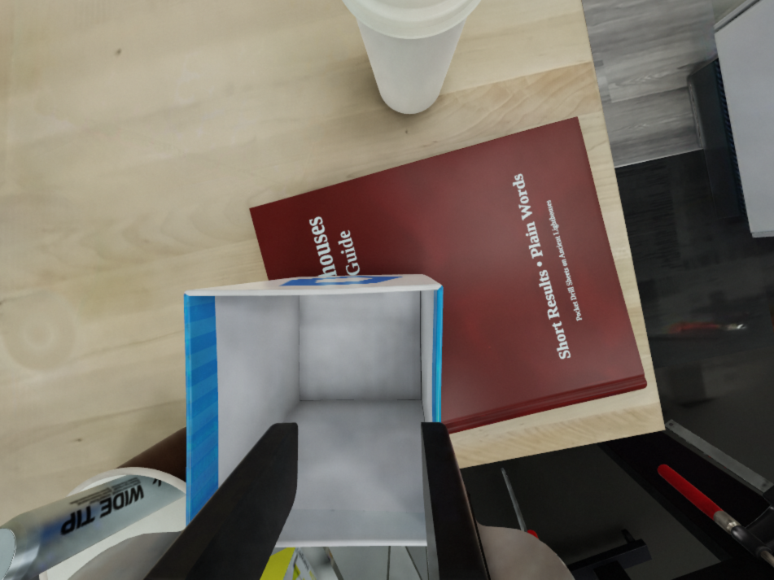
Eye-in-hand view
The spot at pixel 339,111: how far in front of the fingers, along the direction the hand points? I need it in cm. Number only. 13.5
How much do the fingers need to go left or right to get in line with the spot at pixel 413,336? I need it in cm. right: 2.1
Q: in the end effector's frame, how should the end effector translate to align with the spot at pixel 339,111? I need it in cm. left: 4.1 / up: 19.5
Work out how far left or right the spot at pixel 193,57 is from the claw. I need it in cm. left: 17.0
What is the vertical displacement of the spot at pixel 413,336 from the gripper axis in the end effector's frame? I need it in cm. up: 1.0
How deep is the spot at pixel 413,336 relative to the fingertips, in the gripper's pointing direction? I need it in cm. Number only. 10.4
